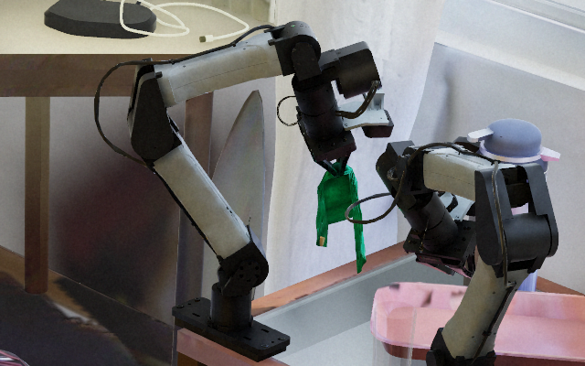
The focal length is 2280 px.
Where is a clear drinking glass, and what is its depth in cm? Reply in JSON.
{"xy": [395, 348], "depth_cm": 330.1}
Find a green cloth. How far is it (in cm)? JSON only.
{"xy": [335, 189], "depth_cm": 353.0}
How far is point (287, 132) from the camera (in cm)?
370.0
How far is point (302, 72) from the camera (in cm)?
333.0
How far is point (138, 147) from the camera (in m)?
3.334
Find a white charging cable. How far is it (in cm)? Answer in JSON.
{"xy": [202, 39], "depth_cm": 385.3}
